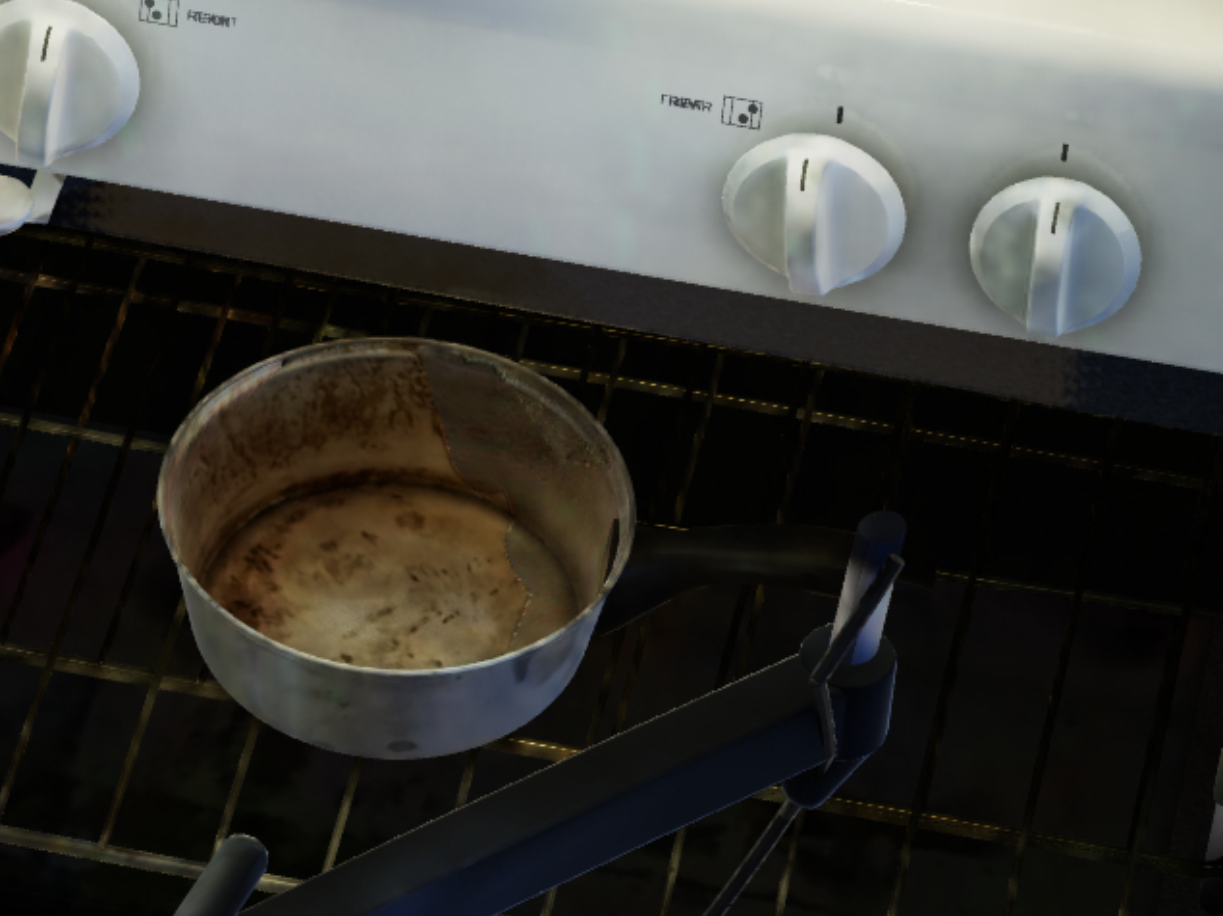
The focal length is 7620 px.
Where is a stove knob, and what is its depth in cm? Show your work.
Pixel: (1044, 278)
Endpoints: (996, 194), (1114, 313)
Size in the image = √((1114 - 996)² + (313 - 194)²) = 168 px
Physical size ≈ 5.5 cm
Distance from the camera = focal length × physical size / size in the image = 7620 × 5.5 / 168 = 249.5 cm
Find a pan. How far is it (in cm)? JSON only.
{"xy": [317, 513], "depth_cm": 270.3}
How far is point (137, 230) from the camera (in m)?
2.59
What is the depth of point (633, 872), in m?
2.93
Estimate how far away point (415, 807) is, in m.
2.95
